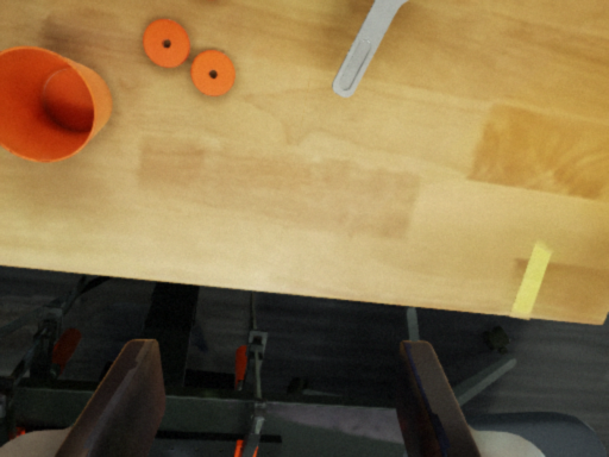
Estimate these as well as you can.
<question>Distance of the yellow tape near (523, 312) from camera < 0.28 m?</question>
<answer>no</answer>
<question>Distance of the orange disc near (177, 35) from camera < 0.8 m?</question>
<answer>yes</answer>
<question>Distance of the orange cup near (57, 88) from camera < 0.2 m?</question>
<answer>no</answer>
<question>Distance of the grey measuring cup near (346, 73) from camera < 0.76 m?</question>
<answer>yes</answer>
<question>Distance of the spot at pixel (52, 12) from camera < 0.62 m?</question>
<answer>yes</answer>
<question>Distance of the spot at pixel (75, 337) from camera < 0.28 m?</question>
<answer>no</answer>
